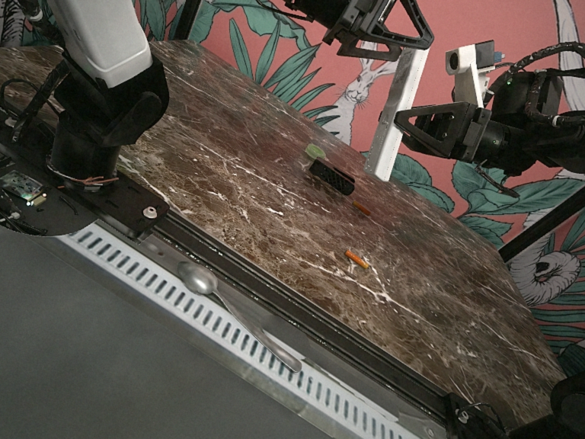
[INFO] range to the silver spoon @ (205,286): 13.4 inches
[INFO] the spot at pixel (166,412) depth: 9.8 inches
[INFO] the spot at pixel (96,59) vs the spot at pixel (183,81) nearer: the spot at pixel (96,59)
